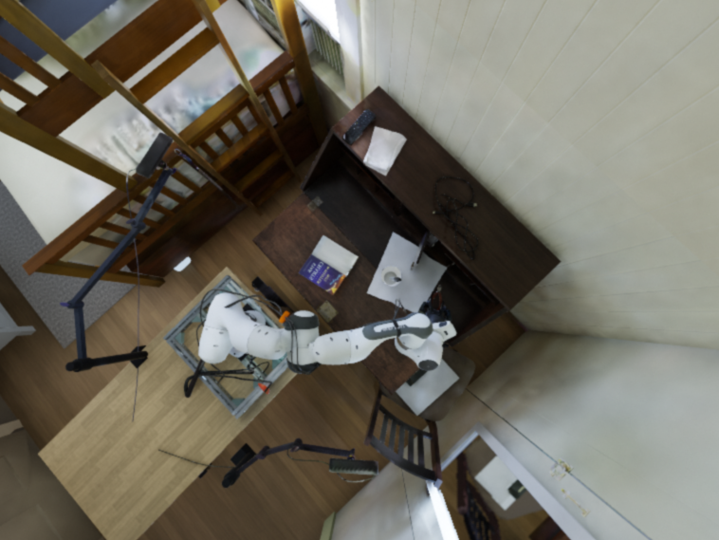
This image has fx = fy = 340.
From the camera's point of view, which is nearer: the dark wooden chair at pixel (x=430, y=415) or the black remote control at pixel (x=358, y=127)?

The black remote control is nearer the lens.

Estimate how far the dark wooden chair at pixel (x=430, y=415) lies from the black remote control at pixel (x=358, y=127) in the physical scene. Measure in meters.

Best guess: 1.46m.

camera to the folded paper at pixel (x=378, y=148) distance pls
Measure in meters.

Estimated at 1.38m.

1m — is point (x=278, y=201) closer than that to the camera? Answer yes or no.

No.

